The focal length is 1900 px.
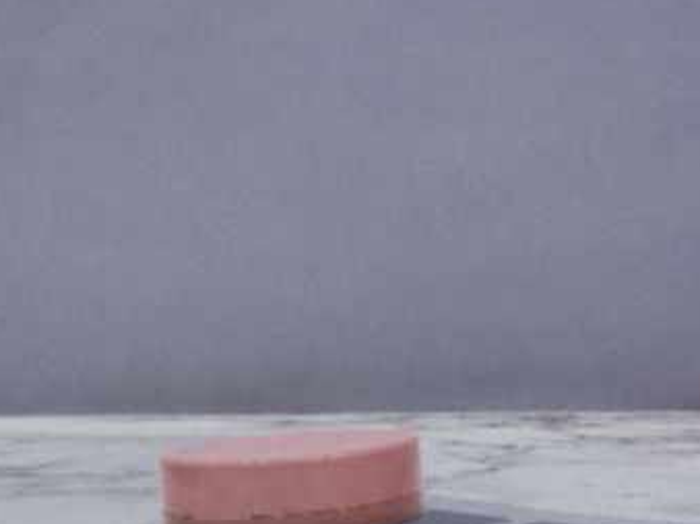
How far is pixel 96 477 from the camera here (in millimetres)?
483

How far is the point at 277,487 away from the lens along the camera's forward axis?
38.0 cm

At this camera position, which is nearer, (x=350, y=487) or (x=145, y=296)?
(x=350, y=487)

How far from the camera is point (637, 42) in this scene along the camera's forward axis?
61.2 centimetres

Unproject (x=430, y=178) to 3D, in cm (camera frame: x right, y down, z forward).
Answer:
(2.6, -2.7, 60.7)

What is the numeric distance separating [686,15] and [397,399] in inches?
6.07

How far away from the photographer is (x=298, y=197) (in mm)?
603

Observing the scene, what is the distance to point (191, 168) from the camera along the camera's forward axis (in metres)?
0.600

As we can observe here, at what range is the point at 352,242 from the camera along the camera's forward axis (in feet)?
1.985

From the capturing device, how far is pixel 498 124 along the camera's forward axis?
0.609 meters

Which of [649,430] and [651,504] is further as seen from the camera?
[649,430]

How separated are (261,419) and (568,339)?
10.3cm

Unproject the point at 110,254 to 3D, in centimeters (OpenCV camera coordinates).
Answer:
(-7.6, -0.2, 59.9)

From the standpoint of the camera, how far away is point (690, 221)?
616 millimetres

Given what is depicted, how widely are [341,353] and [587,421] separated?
7.9 centimetres

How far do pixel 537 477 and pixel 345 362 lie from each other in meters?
0.131

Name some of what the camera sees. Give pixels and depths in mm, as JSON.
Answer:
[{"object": "pink round compact", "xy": [306, 500], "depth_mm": 380}]

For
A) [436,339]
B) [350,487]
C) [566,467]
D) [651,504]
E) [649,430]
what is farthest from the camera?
[436,339]
